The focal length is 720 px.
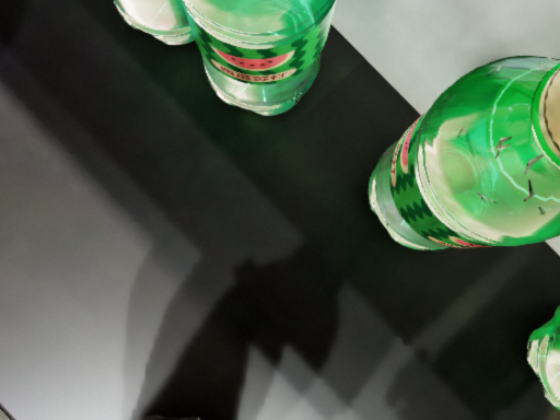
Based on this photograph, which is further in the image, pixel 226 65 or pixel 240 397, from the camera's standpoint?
pixel 240 397

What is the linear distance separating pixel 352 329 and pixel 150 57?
0.19 meters

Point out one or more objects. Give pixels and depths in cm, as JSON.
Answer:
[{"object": "green bottle", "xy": [504, 165], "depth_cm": 19.8}]

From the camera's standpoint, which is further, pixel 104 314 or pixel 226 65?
pixel 104 314

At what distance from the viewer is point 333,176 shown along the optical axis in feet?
1.30

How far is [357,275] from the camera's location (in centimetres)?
39.3

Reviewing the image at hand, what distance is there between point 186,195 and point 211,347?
0.08 meters

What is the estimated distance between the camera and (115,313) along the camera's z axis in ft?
1.28

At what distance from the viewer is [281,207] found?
0.40m

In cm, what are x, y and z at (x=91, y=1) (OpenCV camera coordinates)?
(-10.6, -11.7, 40.2)

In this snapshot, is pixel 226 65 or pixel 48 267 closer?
pixel 226 65

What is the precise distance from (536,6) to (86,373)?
290mm

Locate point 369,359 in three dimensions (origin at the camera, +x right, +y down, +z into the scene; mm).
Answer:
(49, 81, 390)

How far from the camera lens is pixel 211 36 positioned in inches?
10.37

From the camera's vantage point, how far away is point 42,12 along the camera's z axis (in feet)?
1.32

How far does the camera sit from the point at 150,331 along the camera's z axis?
0.39 m

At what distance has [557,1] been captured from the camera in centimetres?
21.5
